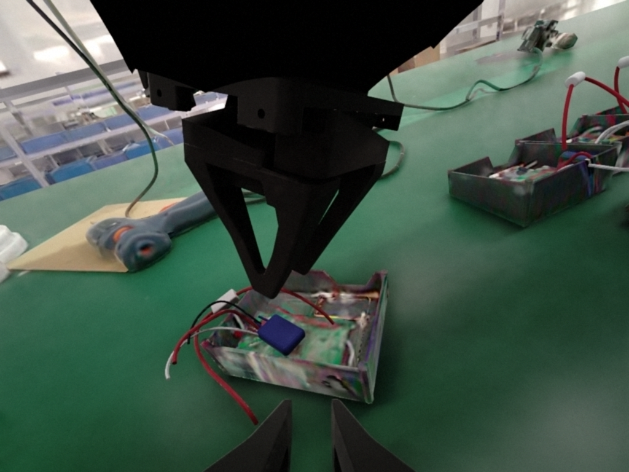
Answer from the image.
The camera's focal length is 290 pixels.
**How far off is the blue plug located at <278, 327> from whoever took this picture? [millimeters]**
173

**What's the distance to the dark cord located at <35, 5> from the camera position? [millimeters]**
316

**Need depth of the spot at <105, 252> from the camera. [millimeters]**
335

